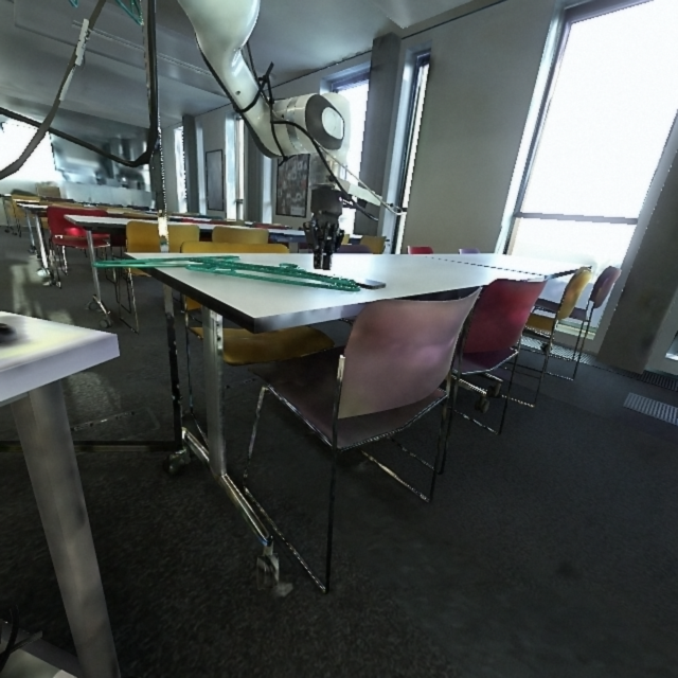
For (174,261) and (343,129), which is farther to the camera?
(174,261)

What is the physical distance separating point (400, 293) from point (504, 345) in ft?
2.062

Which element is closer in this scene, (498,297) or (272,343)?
(498,297)

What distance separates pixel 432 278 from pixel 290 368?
55.4 centimetres

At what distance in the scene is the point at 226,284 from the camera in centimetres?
70.2

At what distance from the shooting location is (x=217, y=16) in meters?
0.439

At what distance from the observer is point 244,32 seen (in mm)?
469

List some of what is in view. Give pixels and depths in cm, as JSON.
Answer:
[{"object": "purple chair", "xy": [370, 386], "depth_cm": 68.6}, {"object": "green hanger", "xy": [290, 273], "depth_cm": 73.5}]

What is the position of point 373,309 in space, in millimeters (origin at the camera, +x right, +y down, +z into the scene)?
(62, -52, 590)

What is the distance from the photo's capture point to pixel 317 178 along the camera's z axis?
0.705 meters

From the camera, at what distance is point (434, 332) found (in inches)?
27.17

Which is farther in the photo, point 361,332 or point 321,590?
point 321,590

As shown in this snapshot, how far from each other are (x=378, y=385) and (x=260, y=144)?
0.555m

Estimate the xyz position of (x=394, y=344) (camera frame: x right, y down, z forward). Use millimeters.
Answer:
(112, 12, 660)

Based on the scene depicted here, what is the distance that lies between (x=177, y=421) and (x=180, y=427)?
0.148 feet

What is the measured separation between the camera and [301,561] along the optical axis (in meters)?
0.891

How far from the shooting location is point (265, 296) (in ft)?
2.086

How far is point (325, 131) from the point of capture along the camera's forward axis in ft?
2.027
